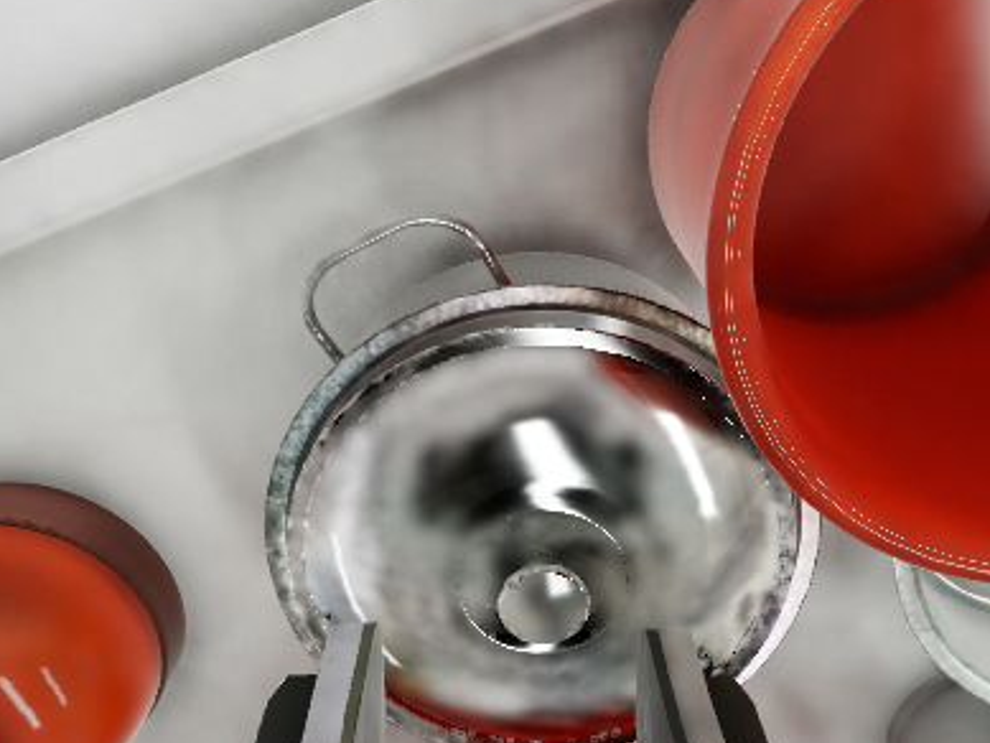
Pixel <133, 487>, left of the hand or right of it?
left

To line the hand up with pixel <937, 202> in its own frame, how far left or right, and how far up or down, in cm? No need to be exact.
8 cm to the right and 5 cm up

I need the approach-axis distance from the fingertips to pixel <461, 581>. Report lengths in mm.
25 mm

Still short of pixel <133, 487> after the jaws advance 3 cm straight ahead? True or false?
true

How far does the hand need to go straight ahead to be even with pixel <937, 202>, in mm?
69 mm

